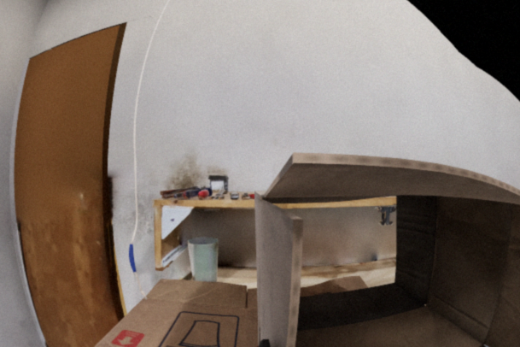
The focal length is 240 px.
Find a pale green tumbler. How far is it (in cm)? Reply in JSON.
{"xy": [199, 254], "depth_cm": 62.2}
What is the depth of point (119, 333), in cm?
33.4
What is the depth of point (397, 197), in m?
0.429
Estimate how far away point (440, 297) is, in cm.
29.1
